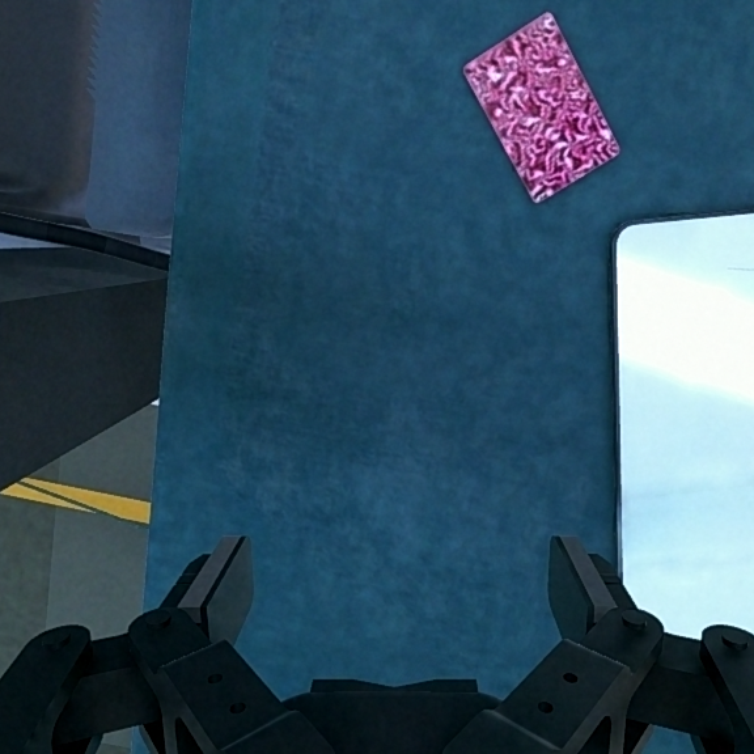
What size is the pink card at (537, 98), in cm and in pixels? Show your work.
Physical size ≈ 8.8 cm
Edges: (505, 39), (580, 177)
Size in the image = √((580 - 505)² + (177 - 39)²) = 157 px
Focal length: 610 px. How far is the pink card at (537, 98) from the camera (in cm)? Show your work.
Distance from the camera = focal length · physical size / size in the image = 610 · 8.8 / 157 = 34.2 cm
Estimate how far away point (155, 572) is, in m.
0.425
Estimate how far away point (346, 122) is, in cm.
35.7
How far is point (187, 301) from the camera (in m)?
0.382
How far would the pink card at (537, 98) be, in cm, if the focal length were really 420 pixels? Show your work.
Distance from the camera = focal length · physical size / size in the image = 420 · 8.8 / 157 = 23.5 cm
